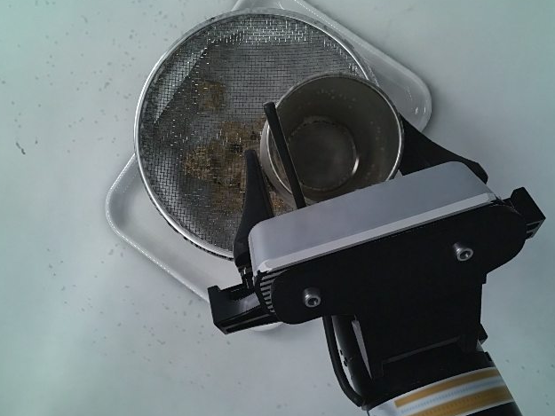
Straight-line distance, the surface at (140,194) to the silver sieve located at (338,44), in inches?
8.4 inches
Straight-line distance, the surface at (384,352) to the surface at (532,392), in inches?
11.8 inches
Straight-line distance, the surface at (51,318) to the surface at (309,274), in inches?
14.5 inches
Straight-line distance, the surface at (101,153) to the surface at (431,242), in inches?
13.9 inches
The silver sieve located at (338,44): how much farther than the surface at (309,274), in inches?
8.0 inches
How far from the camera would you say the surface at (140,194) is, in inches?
15.6 inches
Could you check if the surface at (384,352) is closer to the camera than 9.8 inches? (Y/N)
Y
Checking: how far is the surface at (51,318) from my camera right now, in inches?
16.0 inches
